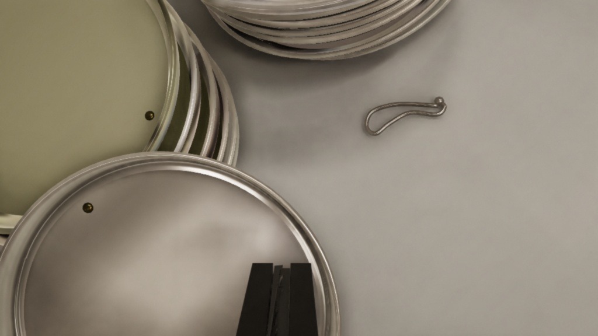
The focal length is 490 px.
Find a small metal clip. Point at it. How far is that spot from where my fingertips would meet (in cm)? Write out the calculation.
Where the fingertips would meet: pixel (282, 303), depth ≈ 15.6 cm
Small metal clip: pixel (441, 100), depth ≈ 23.9 cm
Forward = object depth - fingertip depth = 23.9 - 15.6 = 8.3 cm
Right of the fingertips ≈ 7.5 cm
Down from the fingertips ≈ -7.7 cm
Total distance = √(forward² + right² + down²) = √(8.3² + 7.5² + (-7.7)²) = 13.6 cm
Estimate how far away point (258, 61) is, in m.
0.277
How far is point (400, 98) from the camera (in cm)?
24.9
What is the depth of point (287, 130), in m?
0.260
